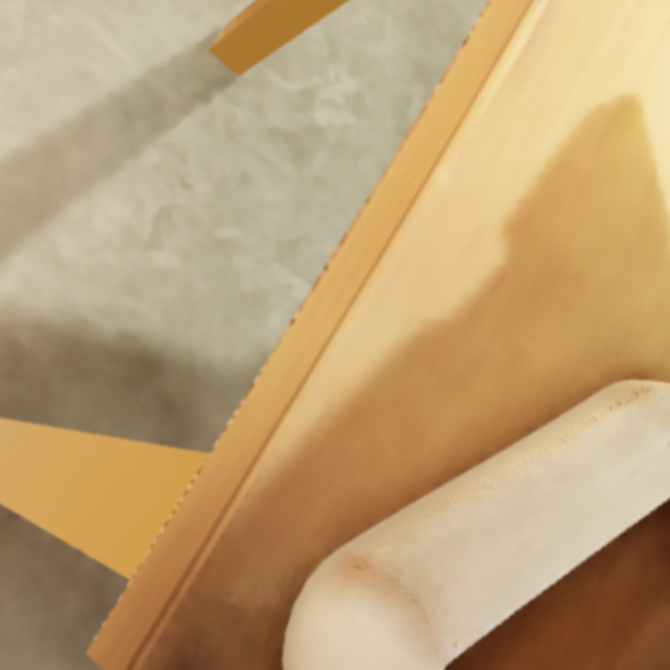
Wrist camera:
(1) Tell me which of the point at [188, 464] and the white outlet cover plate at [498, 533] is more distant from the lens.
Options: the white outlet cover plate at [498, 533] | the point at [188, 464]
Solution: the point at [188, 464]
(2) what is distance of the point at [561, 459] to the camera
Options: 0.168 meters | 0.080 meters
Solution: 0.168 meters
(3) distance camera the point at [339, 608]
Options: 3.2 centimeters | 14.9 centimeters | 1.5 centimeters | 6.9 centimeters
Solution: 14.9 centimeters
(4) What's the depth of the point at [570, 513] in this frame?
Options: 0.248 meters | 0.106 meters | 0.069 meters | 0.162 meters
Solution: 0.162 meters
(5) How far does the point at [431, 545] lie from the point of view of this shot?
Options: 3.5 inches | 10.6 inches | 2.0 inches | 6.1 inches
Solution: 6.1 inches
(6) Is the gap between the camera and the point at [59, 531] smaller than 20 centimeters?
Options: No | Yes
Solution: No
